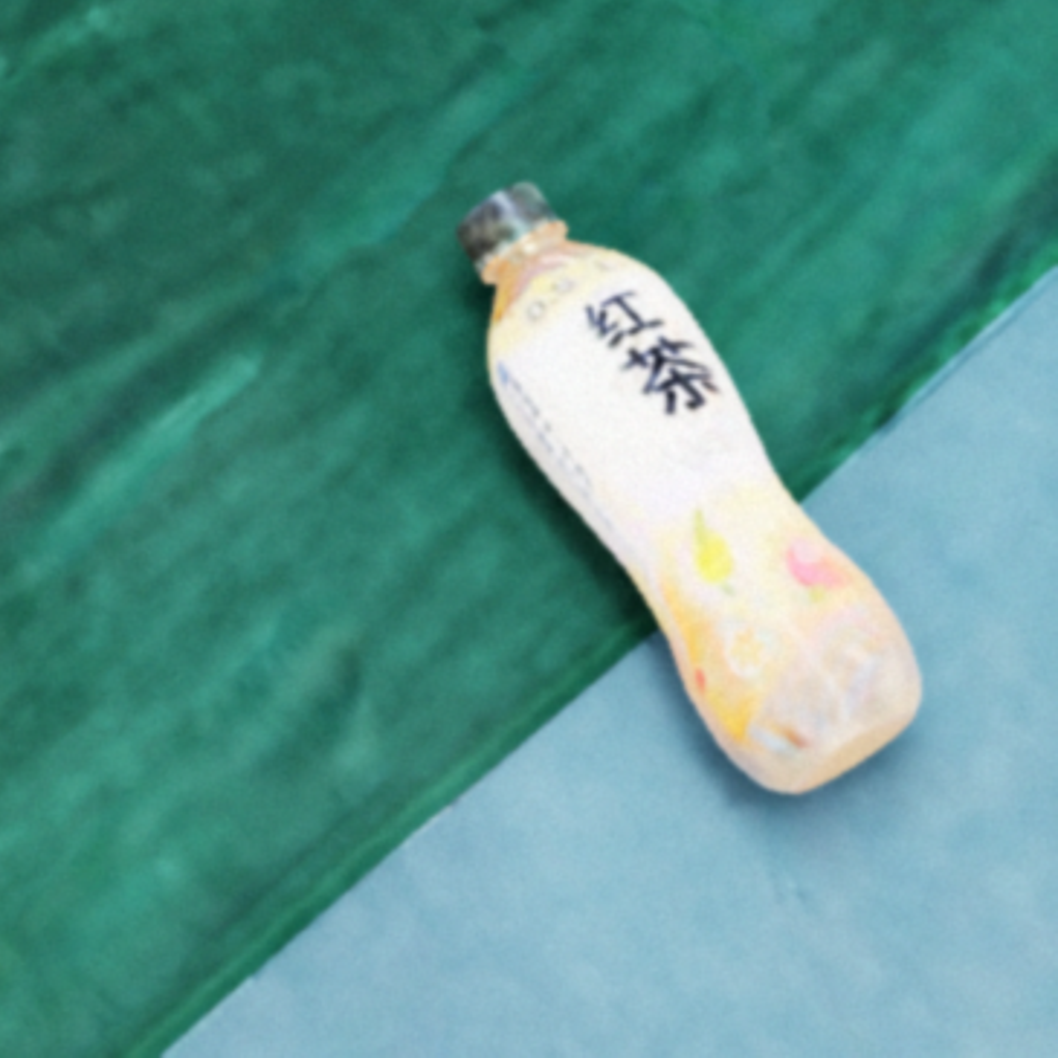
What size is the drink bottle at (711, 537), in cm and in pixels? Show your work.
True size ≈ 19.0 cm
Edges: (516, 243), (860, 760)
Apparent size = √((860 − 516)² + (760 − 243)²) = 621 px
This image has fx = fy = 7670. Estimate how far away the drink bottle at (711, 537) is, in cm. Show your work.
Depth = focal length × true size / apparent size = 7670 × 19.0 / 621 = 234.7 cm
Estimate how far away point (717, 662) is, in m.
2.31
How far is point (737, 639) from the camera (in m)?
2.31
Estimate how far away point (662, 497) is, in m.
2.32
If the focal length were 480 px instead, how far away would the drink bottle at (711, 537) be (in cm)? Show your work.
Depth = focal length × true size / apparent size = 480 × 19.0 / 621 = 14.7 cm
